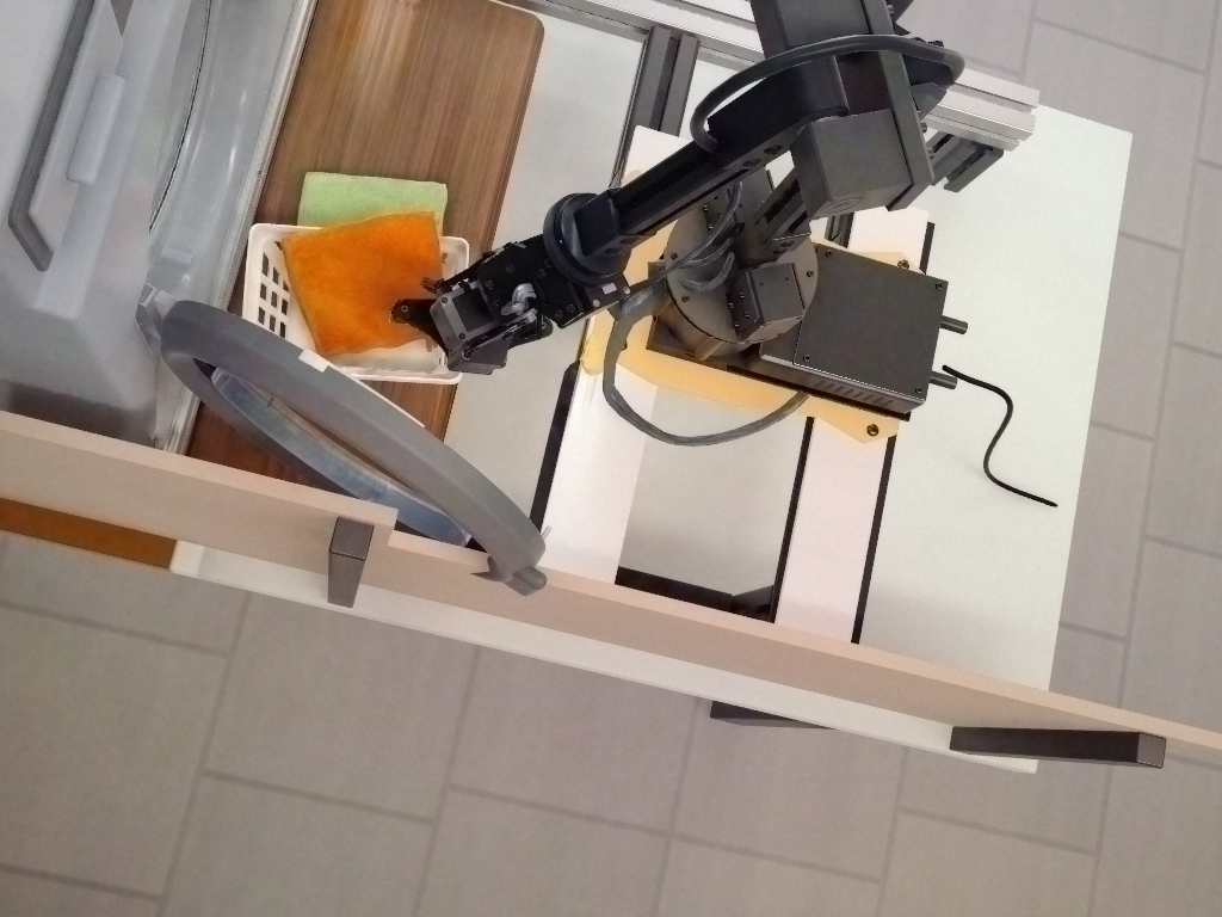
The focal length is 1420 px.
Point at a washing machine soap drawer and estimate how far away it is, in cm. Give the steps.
Position in the image: (78, 157)
Opposite edges: (46, 243), (116, 23)
Size in the image = √((116 − 46)² + (243 − 23)²) = 231 px
True size ≈ 10.1 cm
Distance = focal length × true size ÷ size in the image = 1420 × 10.1 ÷ 231 = 62.1 cm
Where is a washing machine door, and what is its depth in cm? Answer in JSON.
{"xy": [328, 432], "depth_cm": 82.7}
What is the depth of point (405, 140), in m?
1.063
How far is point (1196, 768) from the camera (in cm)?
204.2
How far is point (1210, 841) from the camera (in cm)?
202.7
